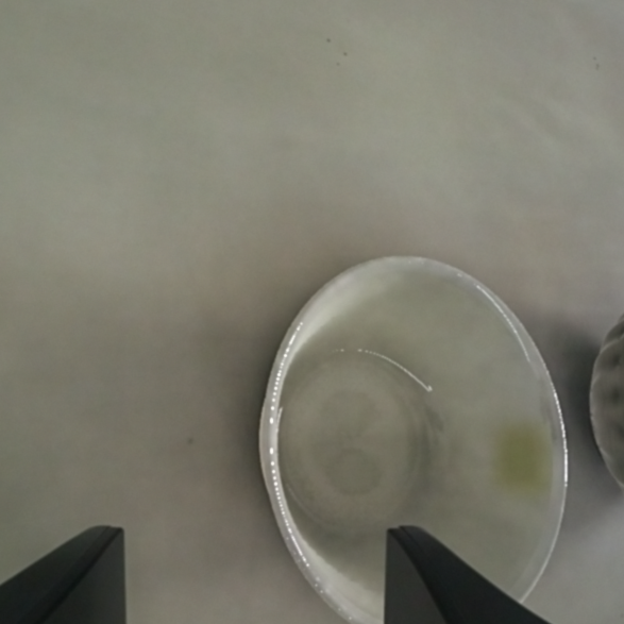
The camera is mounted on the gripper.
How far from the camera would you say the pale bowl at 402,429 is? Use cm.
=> 26.3
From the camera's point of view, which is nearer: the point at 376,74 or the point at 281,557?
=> point at 281,557
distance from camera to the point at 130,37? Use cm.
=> 24.6
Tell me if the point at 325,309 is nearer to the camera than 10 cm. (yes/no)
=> no
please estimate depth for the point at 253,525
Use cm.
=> 22.9
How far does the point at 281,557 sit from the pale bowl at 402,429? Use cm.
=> 7.3
